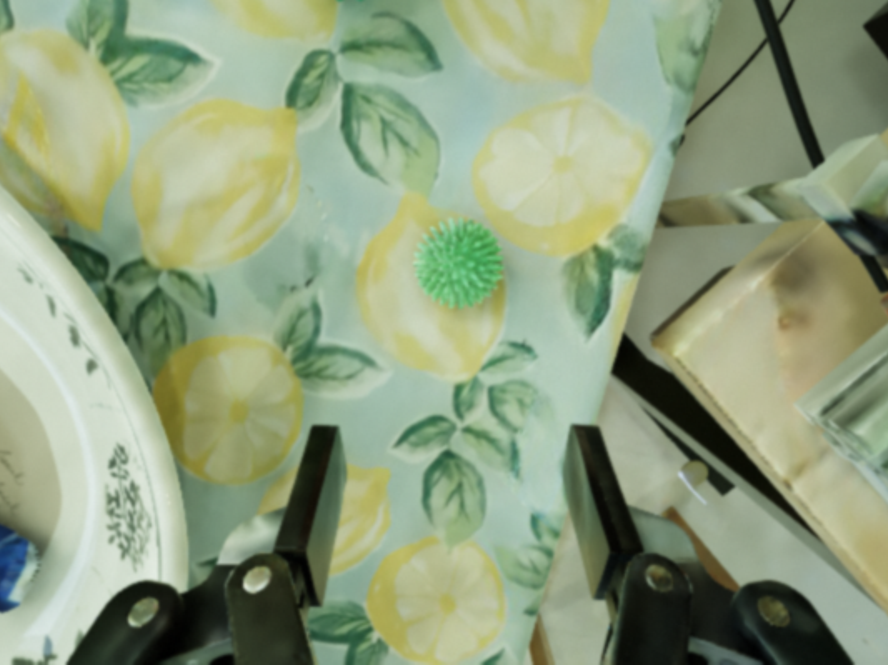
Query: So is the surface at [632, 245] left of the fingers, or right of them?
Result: right
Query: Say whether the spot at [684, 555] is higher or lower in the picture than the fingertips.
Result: lower
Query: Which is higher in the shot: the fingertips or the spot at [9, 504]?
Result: the fingertips
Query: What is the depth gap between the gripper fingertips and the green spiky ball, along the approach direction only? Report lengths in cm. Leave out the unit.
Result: 8.3
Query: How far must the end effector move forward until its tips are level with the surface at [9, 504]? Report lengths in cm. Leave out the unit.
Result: 5.2
